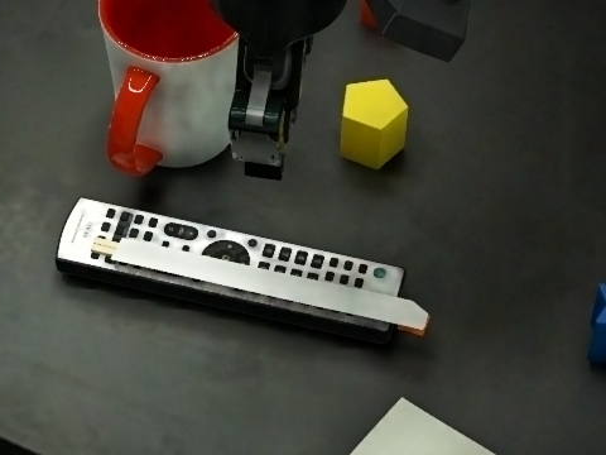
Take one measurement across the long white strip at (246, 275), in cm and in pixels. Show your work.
Real span: about 20.2 cm
Opposite edges: (94, 238), (427, 321)
Span in pixels = sqrt((427 - 94)^2 + (321 - 238)^2) = 343 px
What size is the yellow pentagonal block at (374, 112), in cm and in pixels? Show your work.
Real span: about 5.3 cm
Opposite edges: (371, 166), (377, 81)
Span in pixels = sqrt((377 - 371)^2 + (166 - 81)^2) = 85 px
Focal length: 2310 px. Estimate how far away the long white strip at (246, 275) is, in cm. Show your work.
Distance from the camera = focal length * real span / span in pixels = 2310 * 20.2 / 343 = 136.0 cm
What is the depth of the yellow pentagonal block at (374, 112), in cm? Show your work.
Distance from the camera = focal length * real span / span in pixels = 2310 * 5.3 / 85 = 144.0 cm
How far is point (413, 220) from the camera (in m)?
1.403
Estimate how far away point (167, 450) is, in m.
1.306
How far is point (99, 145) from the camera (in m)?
1.440
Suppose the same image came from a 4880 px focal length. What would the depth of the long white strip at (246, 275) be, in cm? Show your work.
Distance from the camera = focal length * real span / span in pixels = 4880 * 20.2 / 343 = 287.4 cm
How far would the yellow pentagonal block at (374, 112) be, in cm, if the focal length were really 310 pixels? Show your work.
Distance from the camera = focal length * real span / span in pixels = 310 * 5.3 / 85 = 19.3 cm
